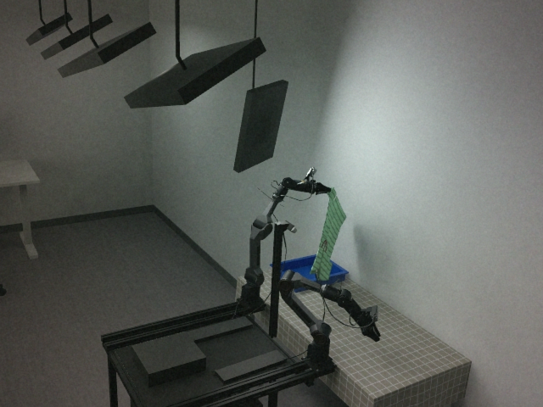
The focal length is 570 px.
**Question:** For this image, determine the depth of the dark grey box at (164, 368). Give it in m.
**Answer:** 2.38 metres

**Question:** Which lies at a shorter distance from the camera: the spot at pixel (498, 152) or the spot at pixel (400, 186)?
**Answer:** The spot at pixel (498, 152)

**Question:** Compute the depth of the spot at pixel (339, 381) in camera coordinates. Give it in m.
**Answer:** 2.54 metres

